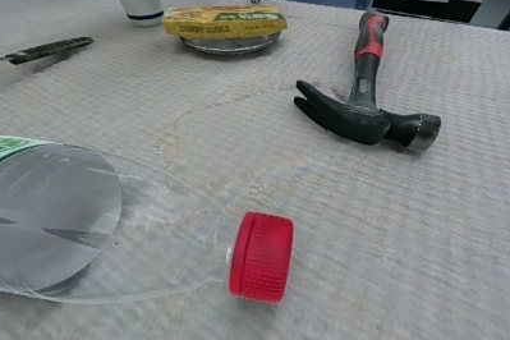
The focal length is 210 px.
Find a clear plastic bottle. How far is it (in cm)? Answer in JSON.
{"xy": [95, 251], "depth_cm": 6.2}
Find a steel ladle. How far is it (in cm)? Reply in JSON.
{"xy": [38, 50], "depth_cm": 23.5}
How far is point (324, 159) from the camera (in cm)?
15.8
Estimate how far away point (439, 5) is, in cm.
36.7
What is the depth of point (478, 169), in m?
0.153
